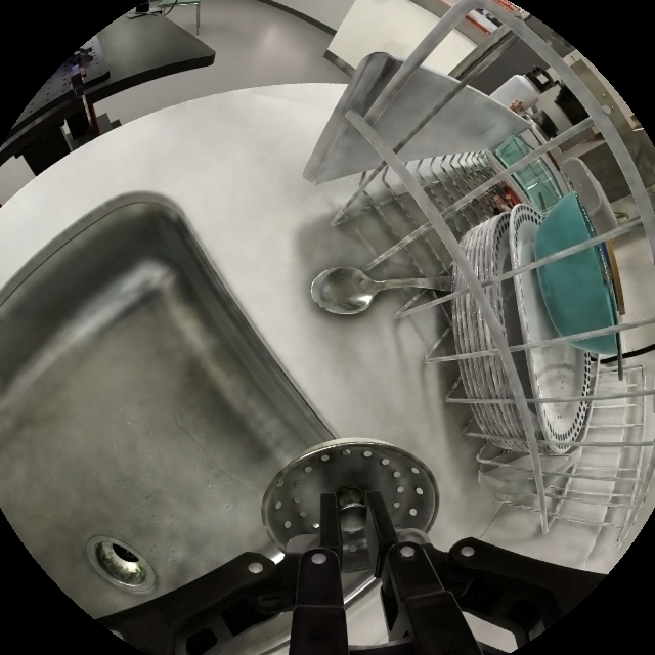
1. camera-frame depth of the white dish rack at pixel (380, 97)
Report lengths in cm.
about 8.6 cm
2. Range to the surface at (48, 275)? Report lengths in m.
about 0.124 m
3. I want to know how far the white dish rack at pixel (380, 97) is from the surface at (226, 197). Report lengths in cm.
about 13.2 cm
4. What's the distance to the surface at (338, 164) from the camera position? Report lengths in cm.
about 15.5 cm
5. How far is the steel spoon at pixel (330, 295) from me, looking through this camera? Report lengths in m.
about 0.184 m
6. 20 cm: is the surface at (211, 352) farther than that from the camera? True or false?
true
